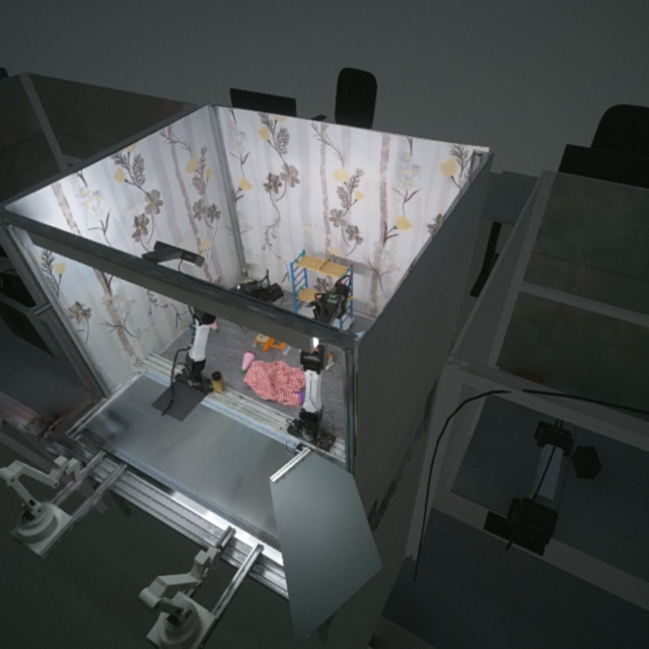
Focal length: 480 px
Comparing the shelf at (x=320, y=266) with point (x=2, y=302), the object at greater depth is the shelf at (x=320, y=266).
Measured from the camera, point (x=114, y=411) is two hundred eleven centimetres away.
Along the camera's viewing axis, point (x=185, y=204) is two hundred twenty-five centimetres out.
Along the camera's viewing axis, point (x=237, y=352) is two hundred thirty-five centimetres out.
